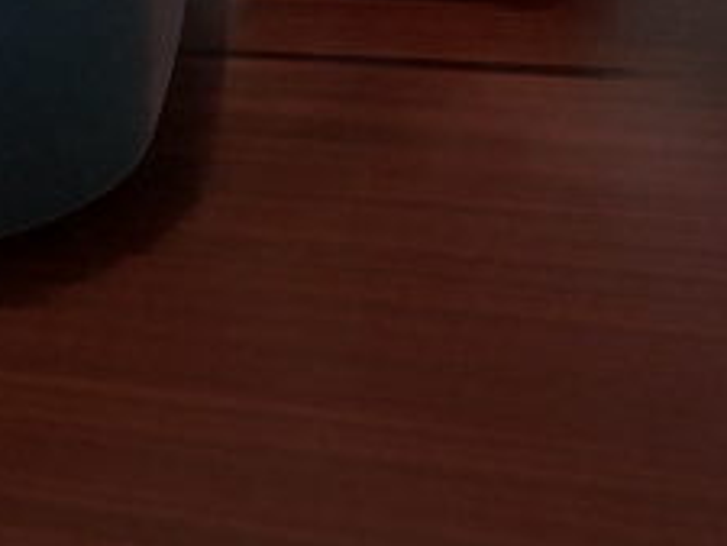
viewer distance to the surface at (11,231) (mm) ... 220
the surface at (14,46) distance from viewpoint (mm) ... 199
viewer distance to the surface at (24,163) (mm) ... 212
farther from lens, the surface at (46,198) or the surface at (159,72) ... surface at (159,72)
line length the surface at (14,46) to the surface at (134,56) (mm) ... 31
